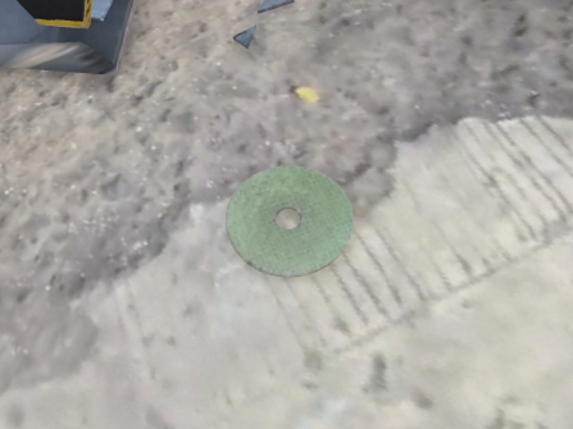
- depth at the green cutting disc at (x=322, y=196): 46.6 centimeters
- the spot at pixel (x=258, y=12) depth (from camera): 54.5 centimeters
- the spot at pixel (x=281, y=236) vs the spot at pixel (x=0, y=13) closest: the spot at pixel (x=281, y=236)
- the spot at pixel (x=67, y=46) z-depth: 49.3 centimeters
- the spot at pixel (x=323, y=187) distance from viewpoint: 46.9 centimeters
